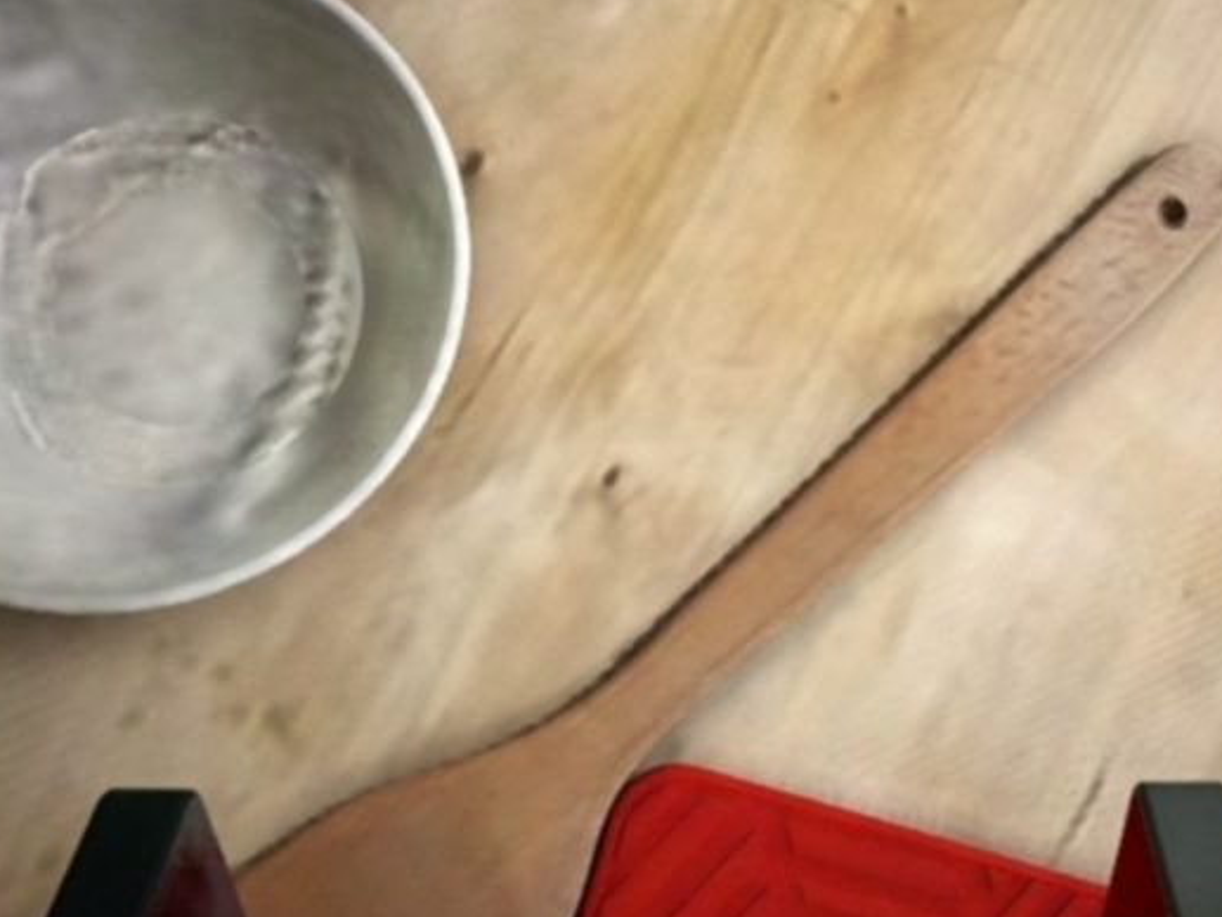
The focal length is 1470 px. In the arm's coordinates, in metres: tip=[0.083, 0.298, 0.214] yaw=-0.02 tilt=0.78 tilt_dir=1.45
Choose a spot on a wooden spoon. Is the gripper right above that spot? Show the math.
Wooden spoon: pixel (466, 842)
Spot straight below the gripper: (635, 672)
Error right in the picture ≈ -0.037 m
Error up in the picture ≈ -0.039 m
Picture right, in the arm's axes = (cos(yaw), sin(yaw)) = (cos(-0.02), sin(-0.02)) = (1.000, -0.020)
Picture up, in the arm's axes = (-sin(yaw), cos(yaw)) = (0.020, 1.000)
Move = error right × picture right + error up × picture up = -0.037 × (1.000, -0.020) + (-0.039) × (0.020, 1.000) = (-0.038, -0.038) m
New position = tip + move = (0.083, 0.298) + (-0.038, -0.038) = (0.045, 0.260) m
Length of the move = √((-0.038)² + (-0.038)²) = 0.054 m
Lined up (within 0.02 m)? 0.054 ≥ 0.02, so no
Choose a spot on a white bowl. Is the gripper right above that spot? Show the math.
White bowl: pixel (213, 216)
Spot straight below the gripper: (635, 672)
Error right in the picture ≈ -0.101 m
Error up in the picture ≈ 0.107 m
Picture right, in the arm's axes = (cos(yaw), sin(yaw)) = (cos(-0.02), sin(-0.02)) = (1.000, -0.020)
Picture up, in the arm's axes = (-sin(yaw), cos(yaw)) = (0.020, 1.000)
Move = error right × picture right + error up × picture up = -0.101 × (1.000, -0.020) + 0.107 × (0.020, 1.000) = (-0.099, 0.109) m
New position = tip + move = (0.083, 0.298) + (-0.099, 0.109) = (-0.016, 0.407) m
Length of the move = √((-0.099)² + 0.109²) = 0.147 m
Lined up (within 0.02 m)? 0.147 ≥ 0.02, so no
